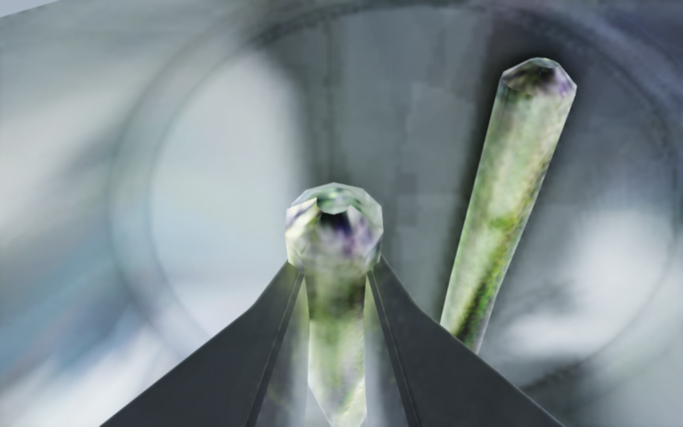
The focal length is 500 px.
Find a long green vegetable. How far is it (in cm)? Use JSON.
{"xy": [501, 168], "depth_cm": 11.1}
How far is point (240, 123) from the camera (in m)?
0.12
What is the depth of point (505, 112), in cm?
10.4
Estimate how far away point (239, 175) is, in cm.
13.5
